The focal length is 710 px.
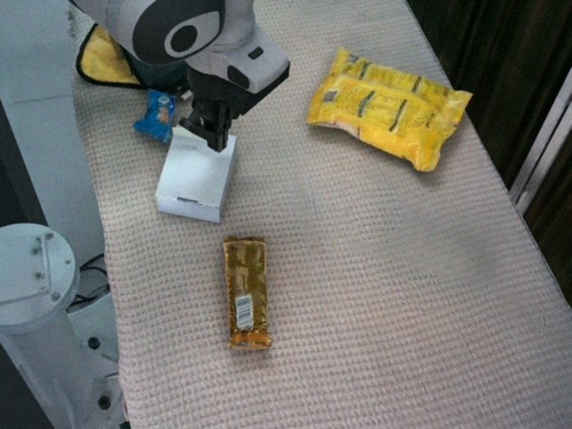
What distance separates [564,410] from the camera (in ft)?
2.883

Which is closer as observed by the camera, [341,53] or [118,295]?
[118,295]

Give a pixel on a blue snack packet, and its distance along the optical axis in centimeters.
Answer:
(153,120), 107.1 centimeters

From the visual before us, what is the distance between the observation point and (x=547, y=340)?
3.055 feet

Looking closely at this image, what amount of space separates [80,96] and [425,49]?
1.933ft

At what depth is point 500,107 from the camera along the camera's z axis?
4.829 feet

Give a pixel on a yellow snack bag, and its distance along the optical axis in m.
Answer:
[415,124], 1.062 m

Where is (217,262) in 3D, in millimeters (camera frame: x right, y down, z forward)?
(-93, 66, 970)

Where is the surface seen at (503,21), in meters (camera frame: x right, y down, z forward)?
(0.414, -0.367, 1.354)

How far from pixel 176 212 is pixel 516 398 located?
51.3 cm

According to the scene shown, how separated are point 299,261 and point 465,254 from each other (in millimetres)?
235

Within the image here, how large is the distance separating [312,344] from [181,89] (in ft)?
1.539

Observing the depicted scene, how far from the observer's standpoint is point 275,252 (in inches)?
38.70

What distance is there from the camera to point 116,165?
3.449ft

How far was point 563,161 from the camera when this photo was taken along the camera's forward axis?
53.10 inches

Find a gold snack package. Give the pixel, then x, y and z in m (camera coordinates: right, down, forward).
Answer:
(250, 283), at (-0.045, 0.087, 0.897)

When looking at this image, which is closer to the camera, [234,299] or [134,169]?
[234,299]

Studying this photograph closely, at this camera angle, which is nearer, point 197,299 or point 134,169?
point 197,299

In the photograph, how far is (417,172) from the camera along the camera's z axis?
1080 mm

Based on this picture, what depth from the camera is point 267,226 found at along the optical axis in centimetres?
100.7
